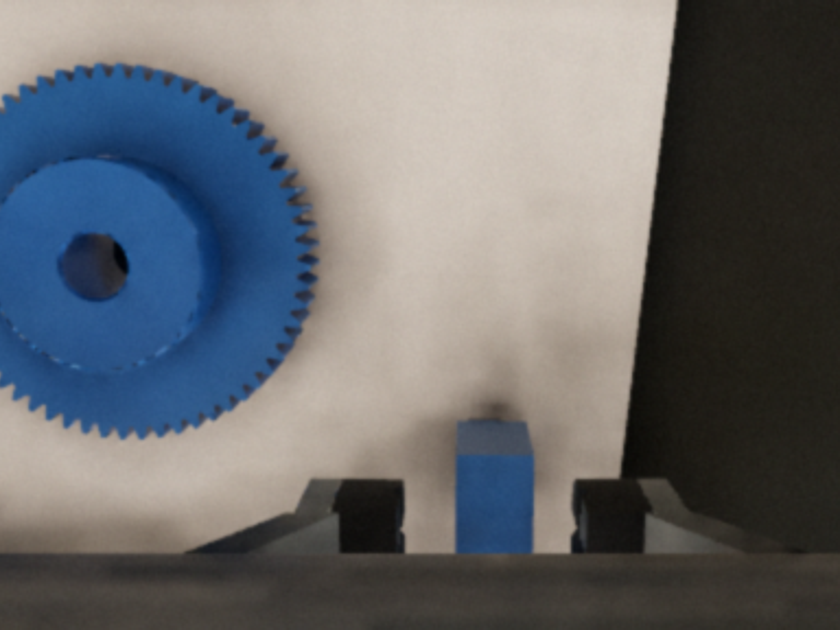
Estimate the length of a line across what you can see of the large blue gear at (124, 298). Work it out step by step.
True span: about 6.2 cm
Endpoints: (124, 63), (124, 439)
Span in the image = 439 - 63 = 376 px
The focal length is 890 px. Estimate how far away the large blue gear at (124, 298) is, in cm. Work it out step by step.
Distance from the camera = focal length * true span / span in the image = 890 * 6.2 / 376 = 14.7 cm
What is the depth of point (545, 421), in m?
0.161
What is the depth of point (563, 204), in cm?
15.4
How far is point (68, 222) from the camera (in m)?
0.135
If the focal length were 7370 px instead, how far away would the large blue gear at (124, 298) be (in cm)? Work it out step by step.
Distance from the camera = focal length * true span / span in the image = 7370 * 6.2 / 376 = 121.5 cm
